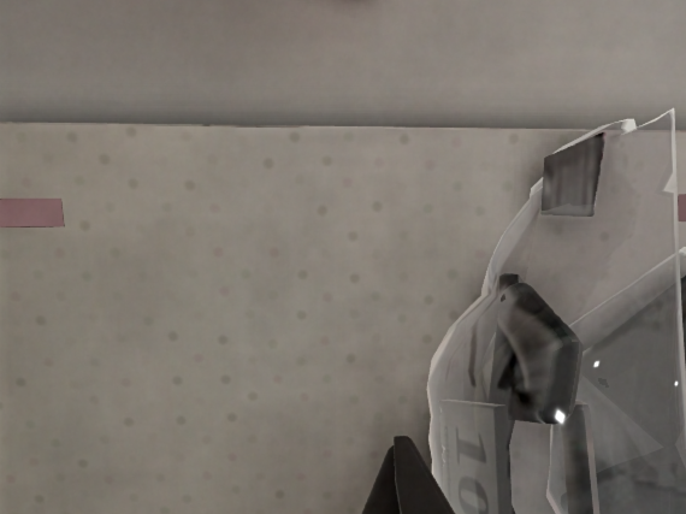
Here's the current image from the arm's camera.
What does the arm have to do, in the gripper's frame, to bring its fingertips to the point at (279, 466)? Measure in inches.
Left by 1.2 in, down by 1.2 in, forward by 1.2 in
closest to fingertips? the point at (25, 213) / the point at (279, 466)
The point at (279, 466)
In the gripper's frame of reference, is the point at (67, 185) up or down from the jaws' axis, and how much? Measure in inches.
Up by 1.6 in
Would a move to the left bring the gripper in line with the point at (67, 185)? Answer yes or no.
Yes
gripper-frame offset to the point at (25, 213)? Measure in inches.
Left by 3.5 in, up by 1.4 in, forward by 1.9 in
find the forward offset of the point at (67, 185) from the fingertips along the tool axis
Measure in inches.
2.1 in
